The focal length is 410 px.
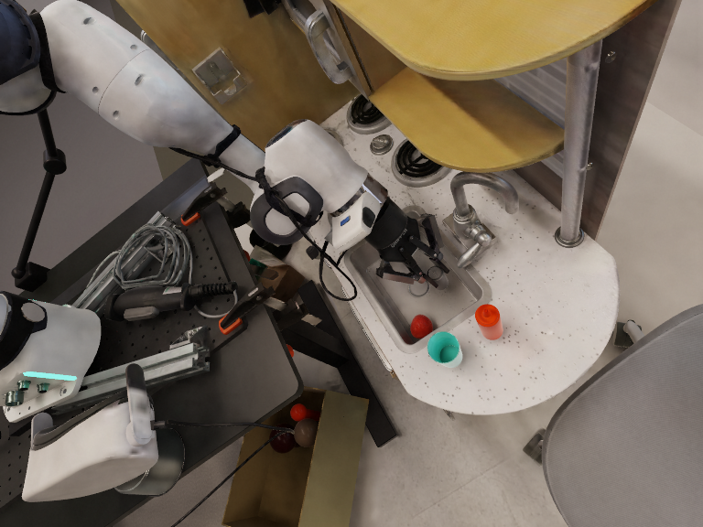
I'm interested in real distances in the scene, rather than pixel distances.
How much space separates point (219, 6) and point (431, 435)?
112.4 centimetres

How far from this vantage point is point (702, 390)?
58.8 cm

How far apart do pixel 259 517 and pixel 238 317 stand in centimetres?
88.7

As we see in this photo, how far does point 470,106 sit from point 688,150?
3.474 feet

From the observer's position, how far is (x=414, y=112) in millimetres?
571

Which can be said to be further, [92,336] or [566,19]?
[92,336]

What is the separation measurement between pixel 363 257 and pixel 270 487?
859mm

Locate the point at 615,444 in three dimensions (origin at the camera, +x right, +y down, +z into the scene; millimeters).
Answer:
(389, 266, 601)

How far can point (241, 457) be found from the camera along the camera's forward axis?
1.16 metres

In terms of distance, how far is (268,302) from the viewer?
666 mm

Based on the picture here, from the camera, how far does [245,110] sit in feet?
2.89

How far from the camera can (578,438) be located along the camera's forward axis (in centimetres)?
62.3

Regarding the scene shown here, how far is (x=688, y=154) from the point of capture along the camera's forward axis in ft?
3.89

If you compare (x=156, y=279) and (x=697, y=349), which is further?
(x=156, y=279)

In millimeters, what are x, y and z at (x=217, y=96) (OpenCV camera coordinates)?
(-263, -327, 799)

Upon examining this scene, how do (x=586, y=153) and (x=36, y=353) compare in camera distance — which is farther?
(x=36, y=353)

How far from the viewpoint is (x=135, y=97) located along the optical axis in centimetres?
49.1
